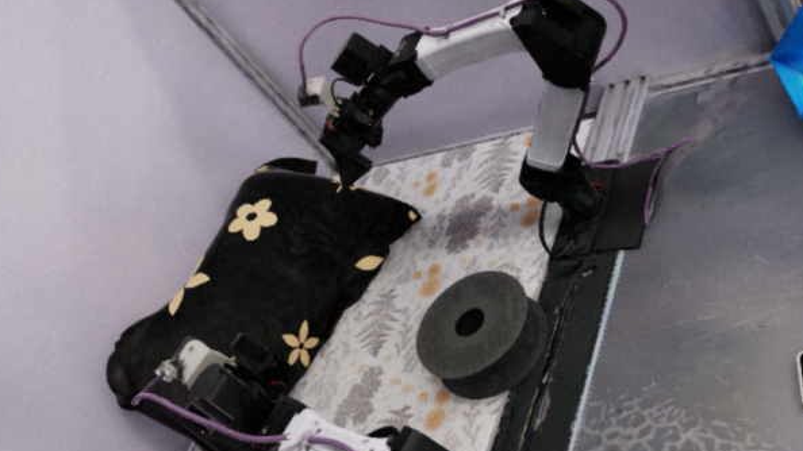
Find the true width of the dark grey round spool located at (490,331). -> approx. 0.2 m
distance camera the dark grey round spool located at (490,331) -> approx. 1.2 m
